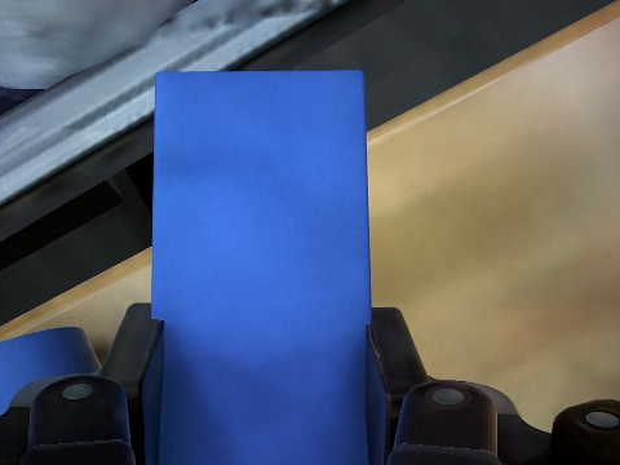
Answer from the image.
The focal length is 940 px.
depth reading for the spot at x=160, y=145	15.9 cm
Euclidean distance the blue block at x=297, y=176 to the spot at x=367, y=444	4.6 cm
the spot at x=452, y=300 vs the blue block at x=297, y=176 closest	the blue block at x=297, y=176
